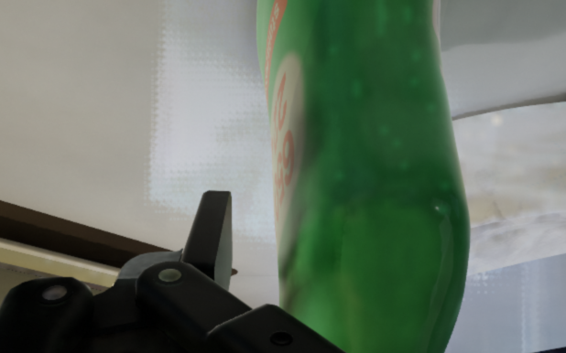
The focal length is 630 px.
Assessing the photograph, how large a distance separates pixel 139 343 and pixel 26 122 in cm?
22.9

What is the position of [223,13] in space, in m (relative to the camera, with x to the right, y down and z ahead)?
(-0.023, -0.062, 0.239)

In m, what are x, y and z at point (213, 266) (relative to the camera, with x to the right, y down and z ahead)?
(-0.013, 0.017, 0.118)

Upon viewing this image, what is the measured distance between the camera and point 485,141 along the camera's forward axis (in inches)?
12.53

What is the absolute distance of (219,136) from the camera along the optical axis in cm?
31.9

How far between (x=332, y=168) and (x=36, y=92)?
0.193m

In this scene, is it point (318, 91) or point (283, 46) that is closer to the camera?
point (318, 91)

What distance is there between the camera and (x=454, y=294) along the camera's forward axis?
0.141 metres

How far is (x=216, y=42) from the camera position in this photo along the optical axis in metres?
0.254

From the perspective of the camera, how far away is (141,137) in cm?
31.9

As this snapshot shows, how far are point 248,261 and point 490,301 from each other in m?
0.245

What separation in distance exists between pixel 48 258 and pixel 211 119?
0.642 ft

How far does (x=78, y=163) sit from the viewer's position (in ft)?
1.120

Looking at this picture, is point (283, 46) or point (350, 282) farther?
point (283, 46)

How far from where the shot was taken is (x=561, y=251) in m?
0.465

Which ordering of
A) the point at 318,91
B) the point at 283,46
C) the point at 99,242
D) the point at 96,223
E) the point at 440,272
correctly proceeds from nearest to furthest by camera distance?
the point at 440,272 < the point at 318,91 < the point at 283,46 < the point at 96,223 < the point at 99,242

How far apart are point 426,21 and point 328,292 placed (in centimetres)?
7.6

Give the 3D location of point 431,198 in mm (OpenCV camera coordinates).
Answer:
(31, 5, 131)

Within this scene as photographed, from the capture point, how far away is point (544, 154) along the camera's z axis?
1.064 ft

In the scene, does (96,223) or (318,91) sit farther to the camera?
(96,223)

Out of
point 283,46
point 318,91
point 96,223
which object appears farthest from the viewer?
point 96,223

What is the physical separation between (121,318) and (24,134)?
23.7 centimetres

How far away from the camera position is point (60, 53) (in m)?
0.259
